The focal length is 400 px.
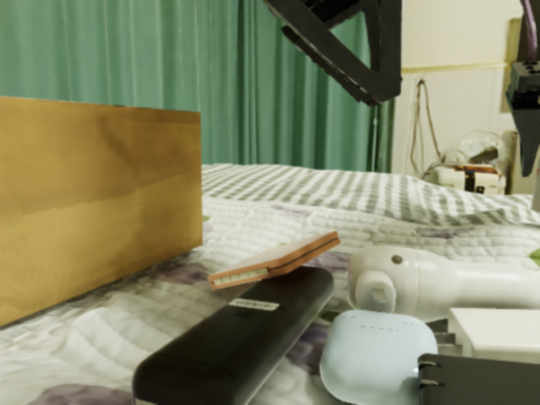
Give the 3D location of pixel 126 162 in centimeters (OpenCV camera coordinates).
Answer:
(-9.3, -2.6, 25.9)

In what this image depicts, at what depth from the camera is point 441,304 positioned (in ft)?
0.733

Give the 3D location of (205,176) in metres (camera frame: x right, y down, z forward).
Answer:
(-0.099, -0.039, 0.609)

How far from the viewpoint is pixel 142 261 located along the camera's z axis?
11.17 inches

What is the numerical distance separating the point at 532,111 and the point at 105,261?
1.148 ft

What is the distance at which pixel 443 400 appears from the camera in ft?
0.418

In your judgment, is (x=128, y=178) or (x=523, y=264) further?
(x=523, y=264)

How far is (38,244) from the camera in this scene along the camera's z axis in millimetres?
215

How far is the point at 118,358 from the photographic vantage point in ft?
0.638

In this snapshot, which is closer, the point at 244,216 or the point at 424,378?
the point at 424,378

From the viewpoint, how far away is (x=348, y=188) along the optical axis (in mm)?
529

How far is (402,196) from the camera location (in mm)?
491

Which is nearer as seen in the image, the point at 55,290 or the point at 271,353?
the point at 271,353

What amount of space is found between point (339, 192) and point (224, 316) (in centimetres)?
35.2

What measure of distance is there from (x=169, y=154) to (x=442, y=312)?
20.9 centimetres

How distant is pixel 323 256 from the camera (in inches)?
13.06

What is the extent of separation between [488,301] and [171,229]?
217 millimetres
